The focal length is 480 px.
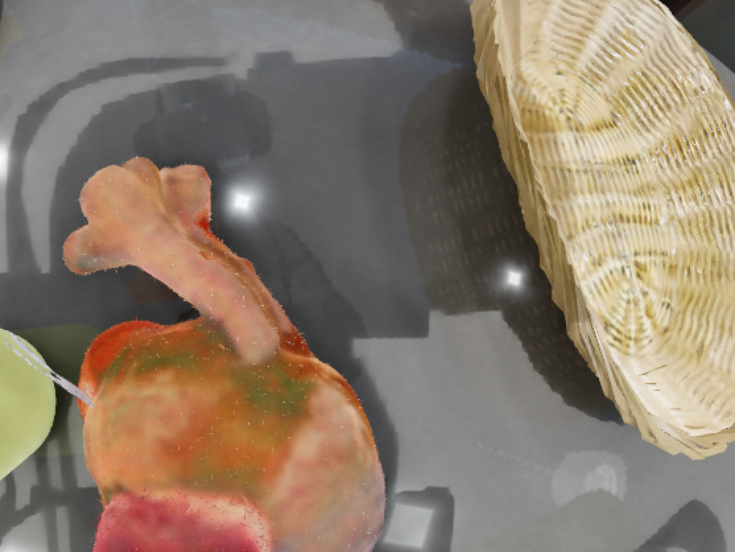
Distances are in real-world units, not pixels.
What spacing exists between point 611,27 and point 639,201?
0.295ft

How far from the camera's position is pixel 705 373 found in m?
0.183

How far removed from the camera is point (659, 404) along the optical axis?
16.5 centimetres

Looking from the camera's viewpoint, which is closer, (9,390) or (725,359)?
(9,390)

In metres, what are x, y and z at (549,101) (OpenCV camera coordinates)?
(0.093, -0.088, 0.219)

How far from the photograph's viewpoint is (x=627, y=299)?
8.18 inches

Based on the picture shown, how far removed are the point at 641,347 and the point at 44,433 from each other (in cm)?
26.5

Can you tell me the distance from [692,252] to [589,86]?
99mm

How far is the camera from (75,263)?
4.90 inches

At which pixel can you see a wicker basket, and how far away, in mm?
(612,89), 227 mm

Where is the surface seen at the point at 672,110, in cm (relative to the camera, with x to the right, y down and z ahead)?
(16.4, -9.1, 21.0)

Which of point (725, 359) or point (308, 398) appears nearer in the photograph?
point (308, 398)

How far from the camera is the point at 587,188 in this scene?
0.215 m

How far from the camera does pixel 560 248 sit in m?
0.145

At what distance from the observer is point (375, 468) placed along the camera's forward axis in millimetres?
123

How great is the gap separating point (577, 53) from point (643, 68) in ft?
0.121

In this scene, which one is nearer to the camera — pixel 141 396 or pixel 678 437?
pixel 141 396

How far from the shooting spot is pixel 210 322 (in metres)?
0.119
